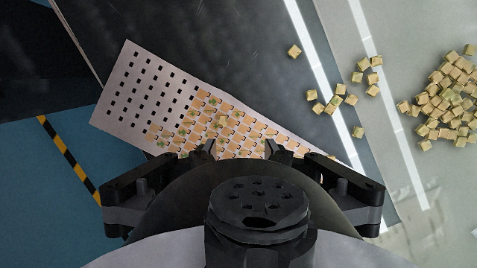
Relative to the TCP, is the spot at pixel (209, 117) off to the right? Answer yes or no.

No

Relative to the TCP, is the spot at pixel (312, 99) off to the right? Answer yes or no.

Yes

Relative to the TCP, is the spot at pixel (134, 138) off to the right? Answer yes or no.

No

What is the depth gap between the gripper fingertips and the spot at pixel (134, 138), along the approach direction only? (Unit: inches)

2.9 inches

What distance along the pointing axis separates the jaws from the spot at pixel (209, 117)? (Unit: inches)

3.0 inches

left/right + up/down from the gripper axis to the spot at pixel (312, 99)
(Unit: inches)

Right: 3.1 inches, then up: 1.4 inches

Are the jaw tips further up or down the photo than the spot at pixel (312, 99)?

Down

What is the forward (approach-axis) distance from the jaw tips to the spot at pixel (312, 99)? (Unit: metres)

0.073 metres

